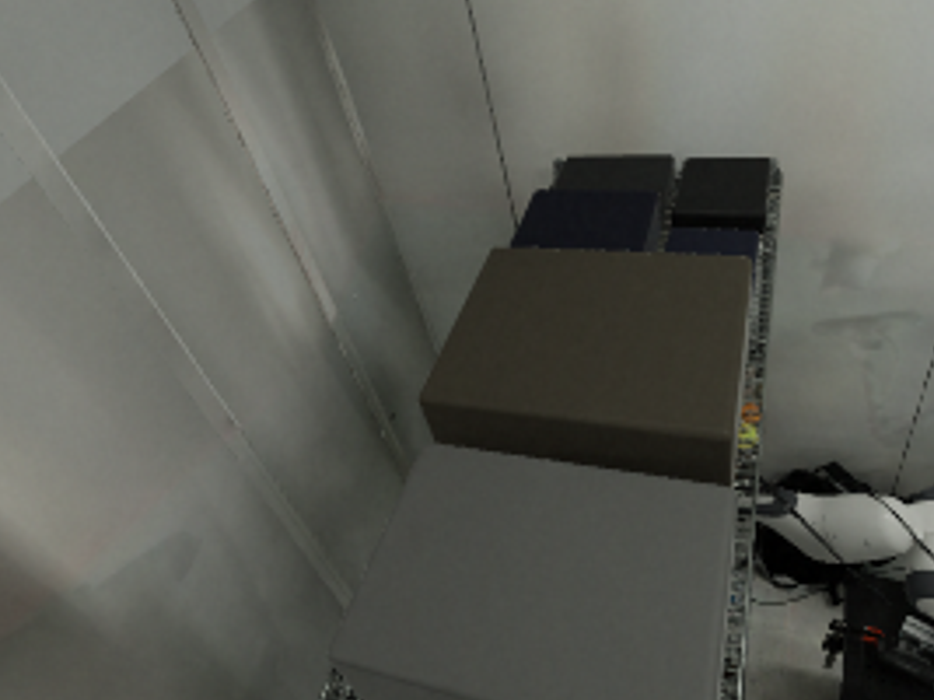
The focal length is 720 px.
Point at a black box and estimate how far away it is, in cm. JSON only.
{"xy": [736, 187], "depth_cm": 153.4}
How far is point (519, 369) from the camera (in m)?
1.092
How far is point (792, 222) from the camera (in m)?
1.800
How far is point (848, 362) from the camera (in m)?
2.067
